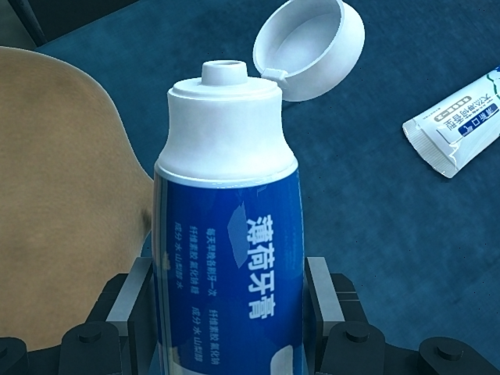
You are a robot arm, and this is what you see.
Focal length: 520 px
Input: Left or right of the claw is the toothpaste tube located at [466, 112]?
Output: right
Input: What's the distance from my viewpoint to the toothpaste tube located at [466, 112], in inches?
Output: about 15.6 inches
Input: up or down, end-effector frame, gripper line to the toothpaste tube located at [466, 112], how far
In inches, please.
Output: 0.3 inches up
